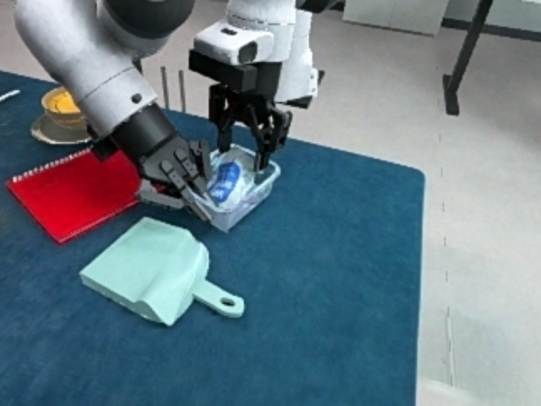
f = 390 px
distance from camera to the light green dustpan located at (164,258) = 50.1 cm
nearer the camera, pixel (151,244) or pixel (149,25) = pixel (149,25)
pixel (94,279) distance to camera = 47.9 cm
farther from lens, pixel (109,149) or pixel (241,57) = pixel (109,149)
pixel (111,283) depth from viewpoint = 47.5 cm
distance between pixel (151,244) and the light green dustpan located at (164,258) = 3.5 cm
